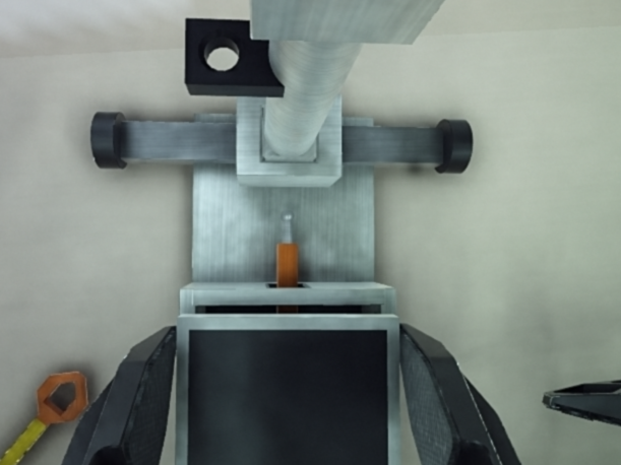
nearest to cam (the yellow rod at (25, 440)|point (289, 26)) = point (289, 26)
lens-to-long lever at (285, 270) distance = 18.7 cm
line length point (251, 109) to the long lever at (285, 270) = 6.4 cm
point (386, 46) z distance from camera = 22.1 cm
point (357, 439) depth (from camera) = 15.0 cm
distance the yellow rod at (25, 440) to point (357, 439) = 14.0 cm
